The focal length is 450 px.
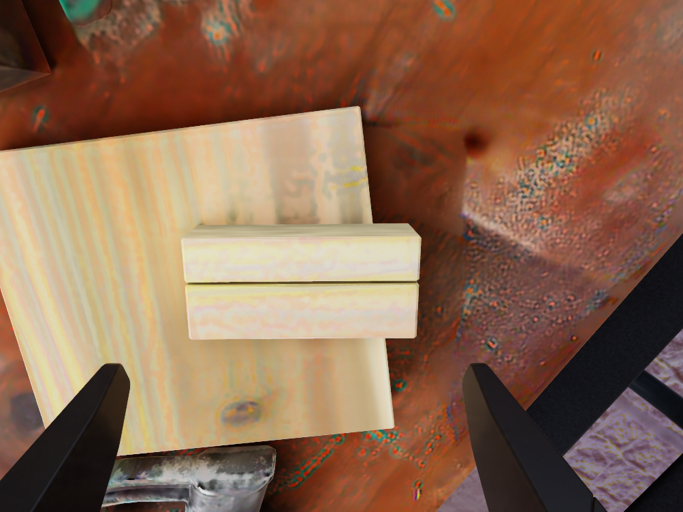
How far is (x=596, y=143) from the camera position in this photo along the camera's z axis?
17.0cm

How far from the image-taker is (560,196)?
17.6 centimetres

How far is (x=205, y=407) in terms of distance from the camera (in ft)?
0.56

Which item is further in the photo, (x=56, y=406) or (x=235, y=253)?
(x=56, y=406)

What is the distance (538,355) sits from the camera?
0.20m

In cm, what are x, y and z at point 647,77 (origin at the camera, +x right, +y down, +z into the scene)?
(10.9, -6.4, 16.5)

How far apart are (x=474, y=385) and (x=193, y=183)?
0.10 meters

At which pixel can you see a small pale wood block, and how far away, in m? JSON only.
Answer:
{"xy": [242, 286], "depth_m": 0.139}

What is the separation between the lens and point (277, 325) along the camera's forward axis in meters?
0.14

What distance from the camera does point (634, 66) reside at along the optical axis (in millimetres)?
163

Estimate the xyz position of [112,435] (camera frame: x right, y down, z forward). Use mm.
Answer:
(-55, 43, 106)

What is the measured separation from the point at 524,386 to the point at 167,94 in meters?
0.18

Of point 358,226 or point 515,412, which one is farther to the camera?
point 358,226

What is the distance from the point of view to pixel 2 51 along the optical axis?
0.12m

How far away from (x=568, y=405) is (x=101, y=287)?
0.67 meters

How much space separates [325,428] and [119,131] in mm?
137

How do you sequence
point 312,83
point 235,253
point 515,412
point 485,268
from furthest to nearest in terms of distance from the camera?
point 485,268, point 312,83, point 235,253, point 515,412

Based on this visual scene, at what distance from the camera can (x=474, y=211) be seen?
17.5 cm
